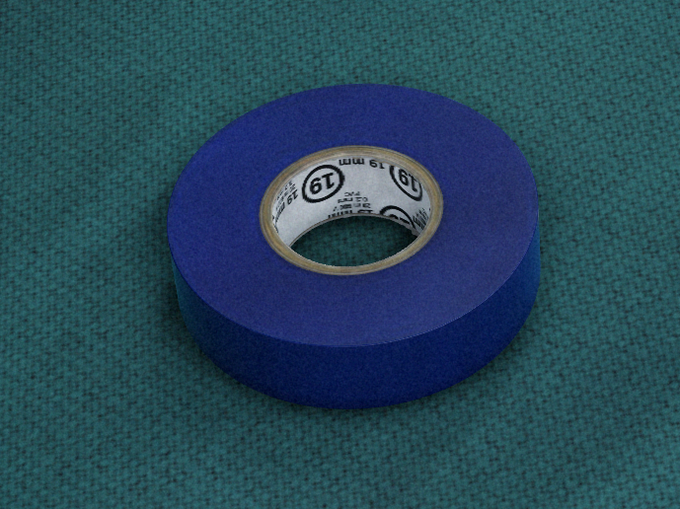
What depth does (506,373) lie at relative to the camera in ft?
1.760

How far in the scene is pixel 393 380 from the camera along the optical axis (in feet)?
1.727

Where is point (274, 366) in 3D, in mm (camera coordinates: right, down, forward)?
(-13, 22, 528)

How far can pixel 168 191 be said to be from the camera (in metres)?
0.579

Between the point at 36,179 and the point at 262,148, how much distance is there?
57 millimetres

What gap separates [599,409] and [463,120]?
0.233ft

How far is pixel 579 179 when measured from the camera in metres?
0.573

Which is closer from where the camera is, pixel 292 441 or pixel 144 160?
pixel 292 441

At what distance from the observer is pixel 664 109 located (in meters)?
0.586

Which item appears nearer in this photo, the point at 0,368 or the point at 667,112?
the point at 0,368

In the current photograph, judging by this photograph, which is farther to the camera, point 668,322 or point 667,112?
point 667,112

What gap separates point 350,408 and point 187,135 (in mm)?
90

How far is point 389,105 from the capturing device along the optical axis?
565 mm

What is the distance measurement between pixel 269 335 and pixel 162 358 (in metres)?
0.033

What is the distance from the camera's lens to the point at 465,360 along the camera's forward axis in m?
0.531

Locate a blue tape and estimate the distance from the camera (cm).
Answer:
(330, 334), 52.1 cm

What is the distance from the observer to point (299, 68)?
604mm

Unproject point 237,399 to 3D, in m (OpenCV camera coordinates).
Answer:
(-0.020, 0.029, 0.537)
